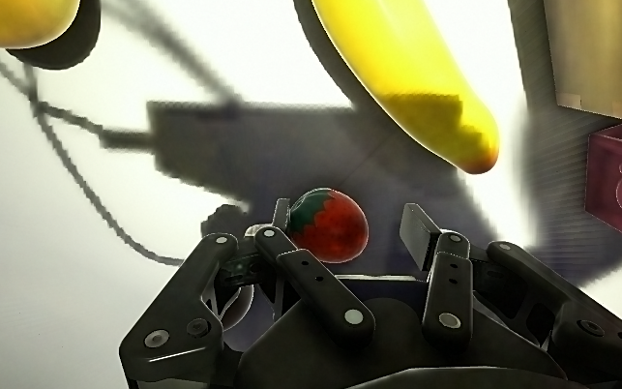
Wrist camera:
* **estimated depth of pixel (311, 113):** 16.2 cm
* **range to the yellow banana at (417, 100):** 12.1 cm
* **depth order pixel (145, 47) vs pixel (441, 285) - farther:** Pixel (145, 47)
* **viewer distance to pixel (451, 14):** 14.0 cm
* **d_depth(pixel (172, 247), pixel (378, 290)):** 11.1 cm
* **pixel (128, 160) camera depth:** 17.7 cm
